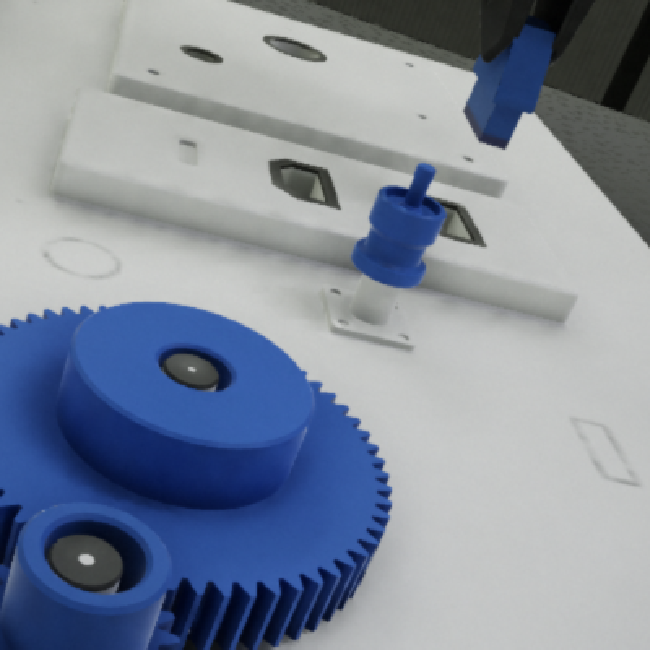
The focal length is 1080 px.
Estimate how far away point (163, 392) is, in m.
0.134
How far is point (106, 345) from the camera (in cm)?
14.0
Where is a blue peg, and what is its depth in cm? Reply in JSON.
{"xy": [532, 56], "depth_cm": 22.8}
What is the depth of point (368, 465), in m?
0.152
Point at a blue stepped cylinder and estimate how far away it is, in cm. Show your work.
Position in the image: (398, 236)
Opposite edges: (379, 282), (431, 165)
Apparent size = sqrt((431 - 379)^2 + (282 - 165)^2) = 128 px
Actual size ≈ 2.4 cm
Distance = focal length * actual size / apparent size = 1080 * 2.4 / 128 = 20.2 cm
